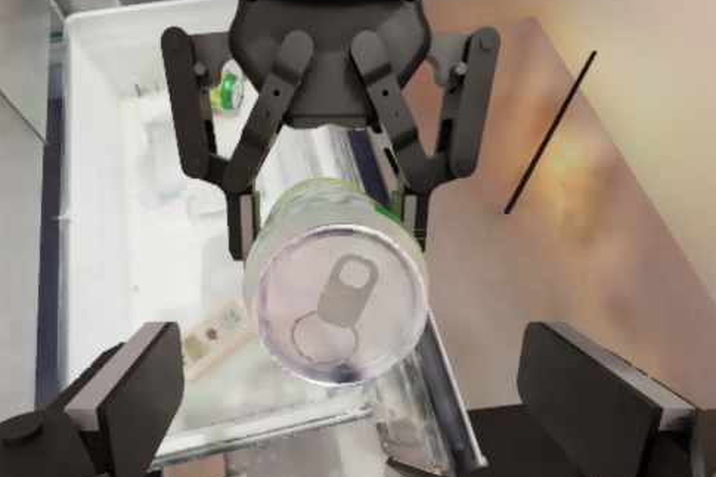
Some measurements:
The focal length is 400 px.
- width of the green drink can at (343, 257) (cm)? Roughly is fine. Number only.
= 6
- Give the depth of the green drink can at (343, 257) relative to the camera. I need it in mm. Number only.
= 123
